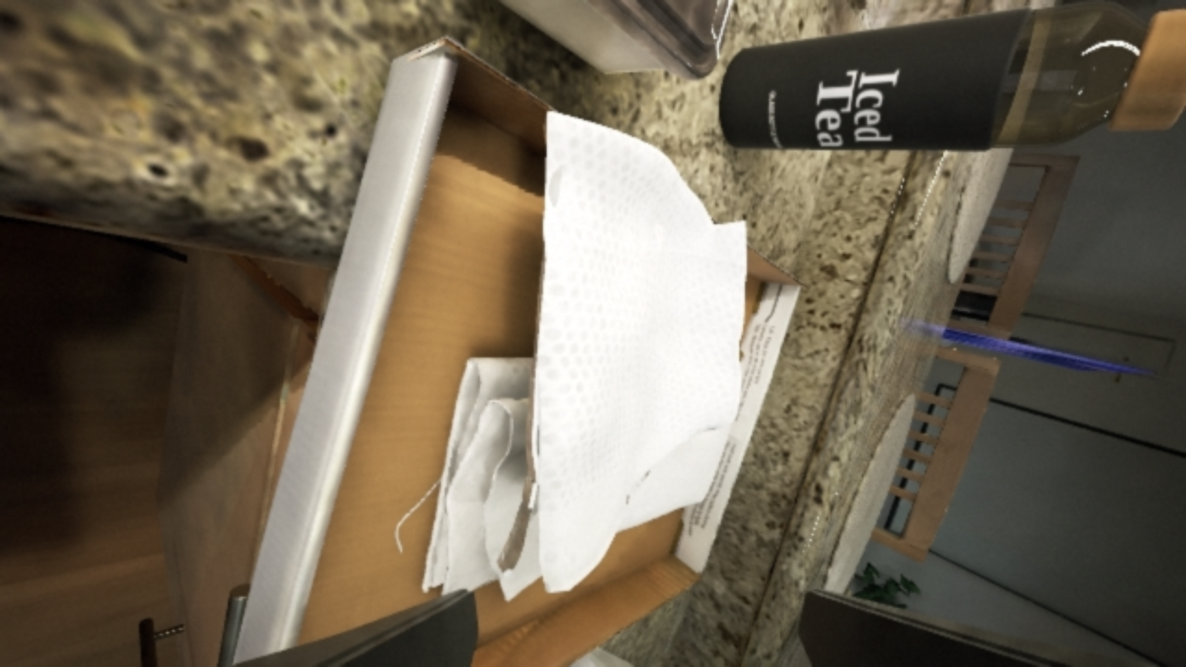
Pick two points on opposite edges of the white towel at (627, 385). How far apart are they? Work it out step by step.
Actual span ~ 18.6 cm
Opposite edges: (611, 540), (653, 146)
Apparent span = sqrt((653 - 611)**2 + (540 - 146)**2) = 396 px
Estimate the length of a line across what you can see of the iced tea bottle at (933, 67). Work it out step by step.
Actual span ~ 7.2 cm
Opposite edges: (929, 20), (940, 151)
Apparent span = sqrt((940 - 929)**2 + (151 - 20)**2) = 131 px
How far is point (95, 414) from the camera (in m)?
0.762
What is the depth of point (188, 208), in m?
0.146
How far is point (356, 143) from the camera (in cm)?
17.5
